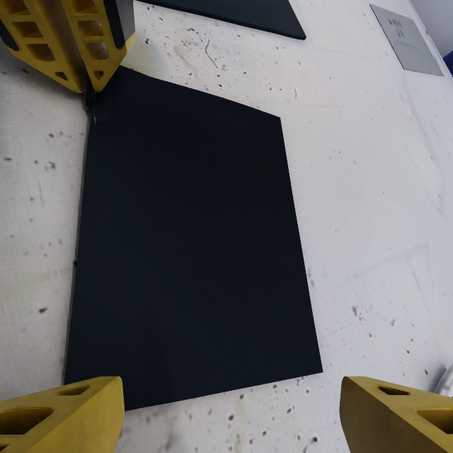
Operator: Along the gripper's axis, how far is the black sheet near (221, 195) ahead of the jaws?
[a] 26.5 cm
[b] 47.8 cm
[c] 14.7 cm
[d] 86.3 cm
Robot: c
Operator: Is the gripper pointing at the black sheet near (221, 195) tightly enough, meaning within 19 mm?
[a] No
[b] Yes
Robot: a
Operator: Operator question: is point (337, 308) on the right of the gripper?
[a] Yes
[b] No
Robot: a
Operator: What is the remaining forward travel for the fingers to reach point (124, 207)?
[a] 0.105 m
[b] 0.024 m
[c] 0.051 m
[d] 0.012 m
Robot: a
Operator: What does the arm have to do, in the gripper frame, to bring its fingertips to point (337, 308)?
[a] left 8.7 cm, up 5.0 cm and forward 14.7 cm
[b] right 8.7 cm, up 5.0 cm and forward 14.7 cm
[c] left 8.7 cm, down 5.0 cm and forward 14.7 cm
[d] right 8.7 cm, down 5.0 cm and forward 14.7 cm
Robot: d
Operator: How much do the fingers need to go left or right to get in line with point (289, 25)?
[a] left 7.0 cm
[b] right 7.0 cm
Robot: b
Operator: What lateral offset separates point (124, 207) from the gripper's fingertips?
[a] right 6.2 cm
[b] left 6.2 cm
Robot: b
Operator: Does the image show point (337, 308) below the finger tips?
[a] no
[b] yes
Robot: a
